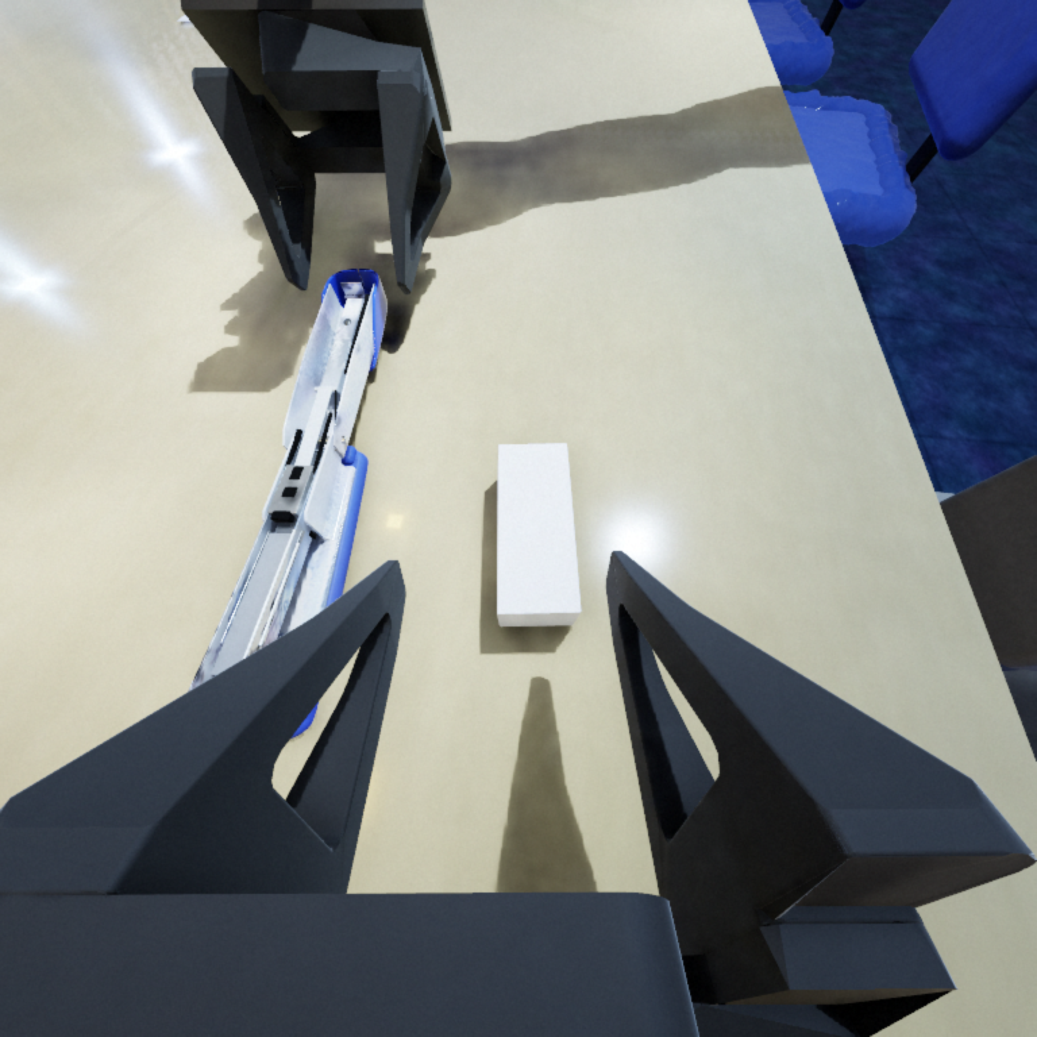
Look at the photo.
In real life, the white box is about 7.7cm long.
The white box is approximately 3.1cm in width.
The distance between the camera and the white box comes out to 15.9cm.
